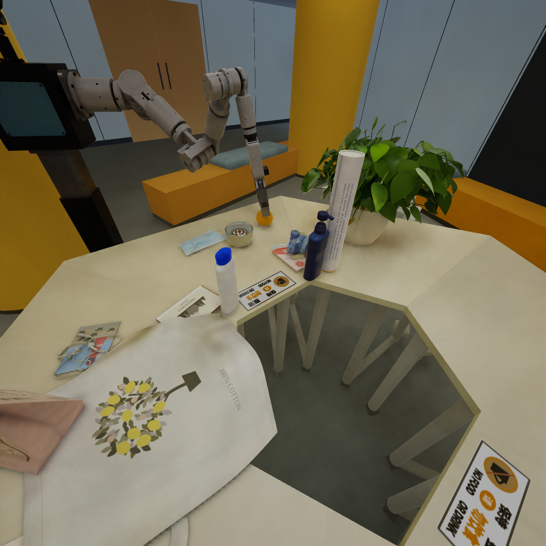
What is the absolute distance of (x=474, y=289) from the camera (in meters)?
0.823

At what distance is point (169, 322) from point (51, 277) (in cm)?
50.6

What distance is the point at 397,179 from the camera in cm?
74.2

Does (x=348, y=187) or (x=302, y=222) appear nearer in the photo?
(x=348, y=187)

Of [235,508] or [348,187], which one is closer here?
[235,508]

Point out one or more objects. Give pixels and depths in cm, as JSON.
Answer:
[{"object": "white bottle", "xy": [229, 276], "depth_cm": 62.6}, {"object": "green plant", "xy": [402, 170], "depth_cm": 74.5}, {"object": "white printed sticker", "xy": [275, 283], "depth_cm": 81.9}, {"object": "white canvas tote bag", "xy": [189, 439], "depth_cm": 47.2}]

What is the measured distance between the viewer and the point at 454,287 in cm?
82.9

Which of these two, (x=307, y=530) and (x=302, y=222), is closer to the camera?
(x=307, y=530)

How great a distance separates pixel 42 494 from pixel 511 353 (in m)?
1.052

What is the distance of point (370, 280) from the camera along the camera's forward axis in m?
0.845

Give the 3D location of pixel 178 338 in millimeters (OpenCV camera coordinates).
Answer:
(-241, 167, 624)

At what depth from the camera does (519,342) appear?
0.668 m

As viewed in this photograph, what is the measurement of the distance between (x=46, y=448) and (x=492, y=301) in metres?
1.184

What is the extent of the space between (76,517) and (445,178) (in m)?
1.185

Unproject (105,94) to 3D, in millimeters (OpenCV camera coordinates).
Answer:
(-669, -714, 972)

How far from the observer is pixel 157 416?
0.501 meters

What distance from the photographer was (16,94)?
35.61 inches

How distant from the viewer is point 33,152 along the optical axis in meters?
1.033
